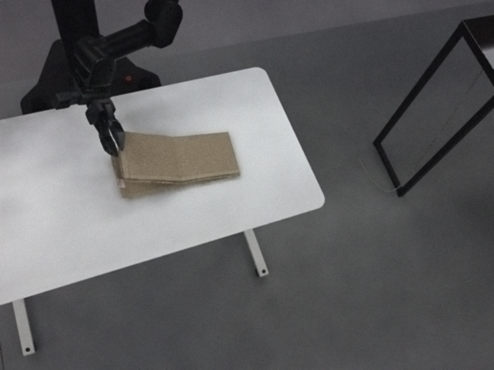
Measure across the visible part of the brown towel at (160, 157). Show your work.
Physical span ≈ 39.1 cm
Endpoints: (113, 167), (231, 143)
Apparent span = √((231 − 113)² + (167 − 143)²) = 120 px
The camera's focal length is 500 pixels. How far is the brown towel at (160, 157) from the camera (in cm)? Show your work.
Distance = focal length × physical span / apparent span = 500 × 39.1 / 120 = 162.9 cm
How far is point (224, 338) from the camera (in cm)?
218.7
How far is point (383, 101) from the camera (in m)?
2.893
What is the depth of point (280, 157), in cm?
171.4
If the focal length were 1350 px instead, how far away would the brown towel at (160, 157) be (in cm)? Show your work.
Distance = focal length × physical span / apparent span = 1350 × 39.1 / 120 = 439.9 cm
